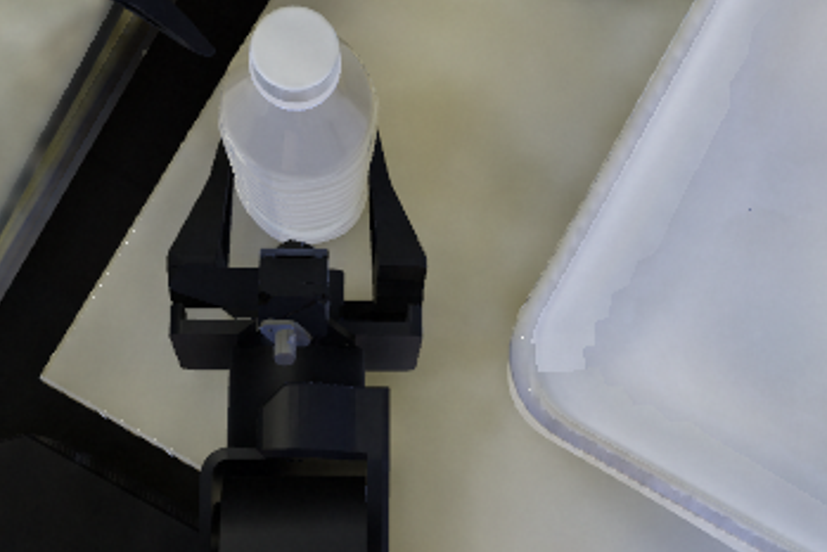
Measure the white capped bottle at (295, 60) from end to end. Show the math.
Actual size: about 3.2 cm
Edge pixels: (295, 7), (295, 101)
Apparent size = 101 - 7 = 94 px
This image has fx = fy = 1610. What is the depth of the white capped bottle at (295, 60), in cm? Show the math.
Distance = focal length * actual size / apparent size = 1610 * 3.2 / 94 = 54.8 cm
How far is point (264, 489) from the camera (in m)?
0.64
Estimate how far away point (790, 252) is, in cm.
76.1
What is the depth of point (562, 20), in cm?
79.0
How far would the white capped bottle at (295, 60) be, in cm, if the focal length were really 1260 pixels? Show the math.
Distance = focal length * actual size / apparent size = 1260 * 3.2 / 94 = 42.9 cm
